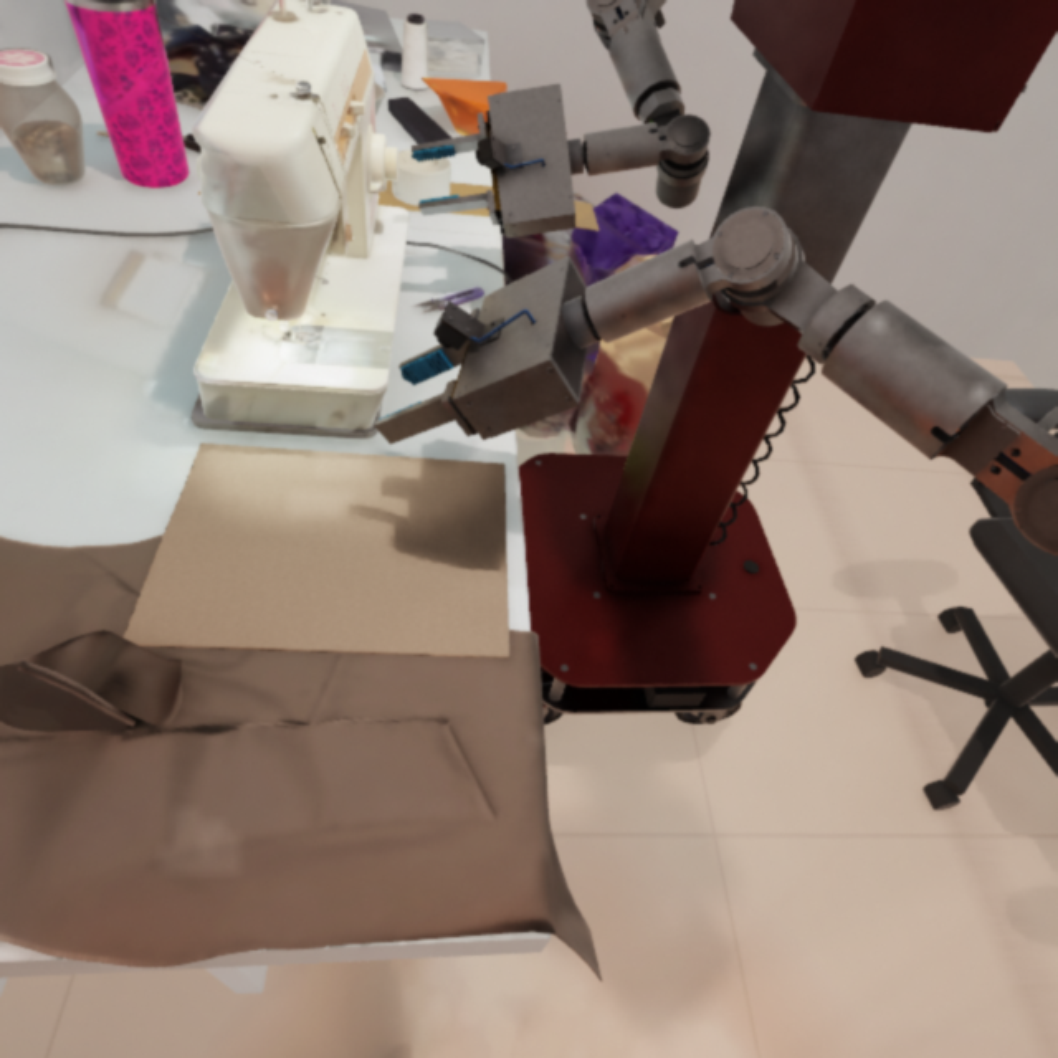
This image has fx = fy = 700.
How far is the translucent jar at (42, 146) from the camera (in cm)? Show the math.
True span ~ 12.2 cm
Edge pixels: (39, 84), (45, 183)
Apparent span = sqrt((45 - 39)**2 + (183 - 84)**2) = 99 px
Depth = focal length * true span / apparent span = 700 * 12.2 / 99 = 86.3 cm
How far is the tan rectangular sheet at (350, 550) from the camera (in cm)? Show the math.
True span ~ 30.0 cm
Edge pixels: (158, 544), (507, 556)
Apparent span = sqrt((507 - 158)**2 + (556 - 544)**2) = 349 px
Depth = focal length * true span / apparent span = 700 * 30.0 / 349 = 60.2 cm
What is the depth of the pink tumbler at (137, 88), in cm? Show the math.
True span ~ 9.6 cm
Edge pixels: (96, 97), (171, 82)
Apparent span = sqrt((171 - 96)**2 + (97 - 82)**2) = 76 px
Depth = focal length * true span / apparent span = 700 * 9.6 / 76 = 88.4 cm
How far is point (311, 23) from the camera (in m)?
0.685
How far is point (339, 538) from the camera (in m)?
0.629
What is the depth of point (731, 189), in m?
0.795
